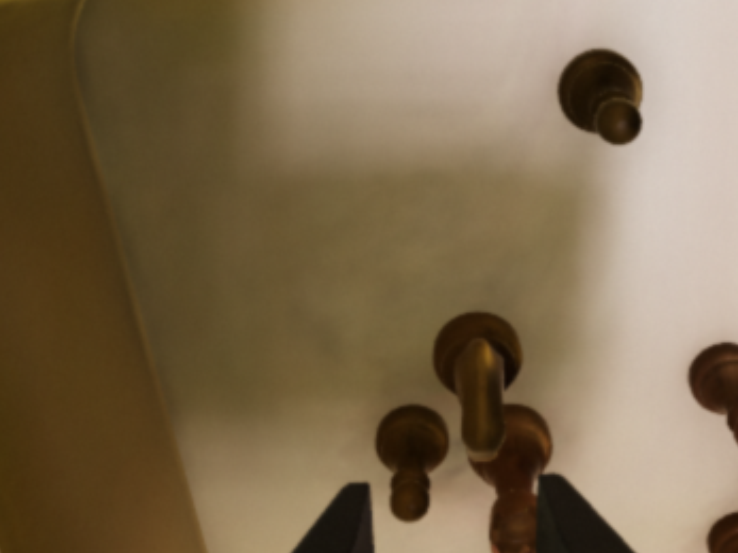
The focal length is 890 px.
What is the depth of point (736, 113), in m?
0.144
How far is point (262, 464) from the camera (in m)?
0.161
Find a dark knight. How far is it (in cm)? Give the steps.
Position in the image: (494, 362)
Endpoints: (477, 312), (477, 461)
Size in the image = 461 - 312 = 149 px
Physical size ≈ 2.5 cm
Distance from the camera = focal length × physical size / size in the image = 890 × 2.5 / 149 = 14.9 cm
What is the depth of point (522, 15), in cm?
13.6
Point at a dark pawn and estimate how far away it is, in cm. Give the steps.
Position in the image: (590, 75)
Endpoints: (557, 96), (642, 96)
Size in the image = 642 - 557 = 85 px
Physical size ≈ 1.3 cm
Distance from the camera = focal length × physical size / size in the image = 890 × 1.3 / 85 = 13.6 cm
